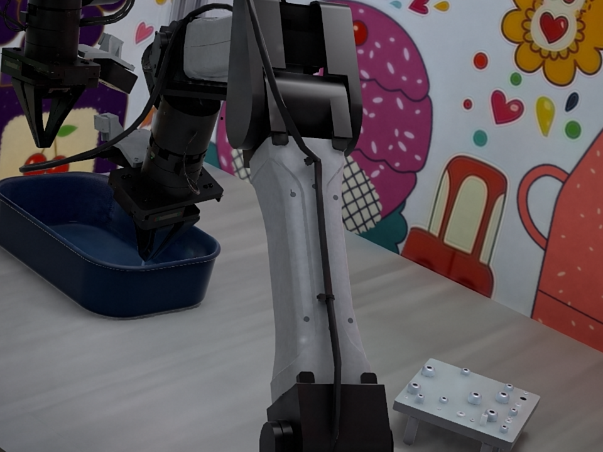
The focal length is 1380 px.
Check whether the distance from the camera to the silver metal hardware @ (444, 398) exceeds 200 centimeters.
no
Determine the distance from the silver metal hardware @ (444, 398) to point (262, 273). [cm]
Roughly 36 centimeters.
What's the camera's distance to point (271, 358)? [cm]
Somewhere near 136 centimeters.
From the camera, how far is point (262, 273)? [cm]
156 centimeters from the camera.
